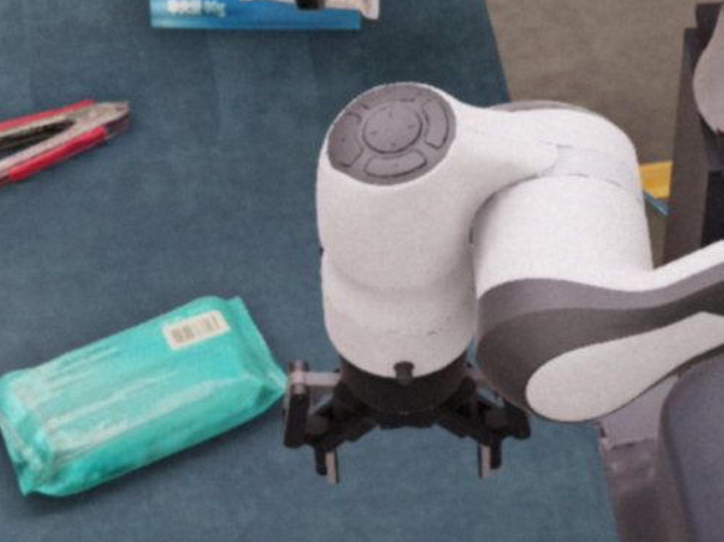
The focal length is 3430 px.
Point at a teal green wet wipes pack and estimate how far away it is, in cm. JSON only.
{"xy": [133, 426], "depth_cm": 244.7}
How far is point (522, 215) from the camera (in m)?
1.853
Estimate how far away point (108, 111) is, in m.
2.657
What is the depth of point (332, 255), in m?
1.907
